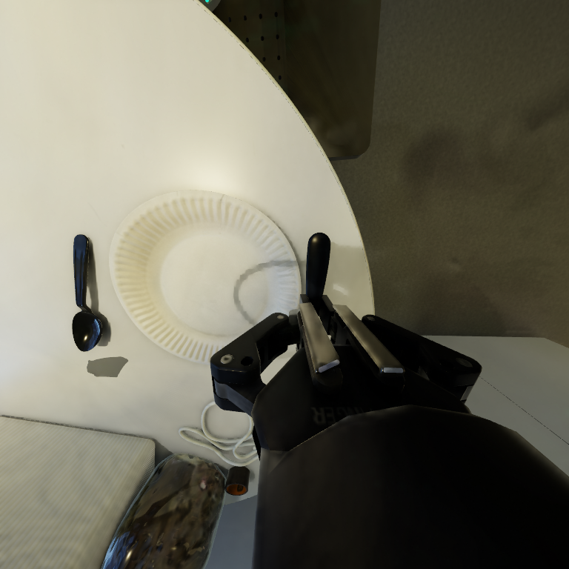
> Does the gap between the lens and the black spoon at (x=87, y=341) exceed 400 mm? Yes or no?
No.
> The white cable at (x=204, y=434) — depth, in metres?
0.313 m.
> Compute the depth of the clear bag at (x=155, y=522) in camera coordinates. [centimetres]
24.9 cm.
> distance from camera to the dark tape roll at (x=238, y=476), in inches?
13.2 in.
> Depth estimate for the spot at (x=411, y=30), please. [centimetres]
91.5 cm.
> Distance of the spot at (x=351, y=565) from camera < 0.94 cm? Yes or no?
No.
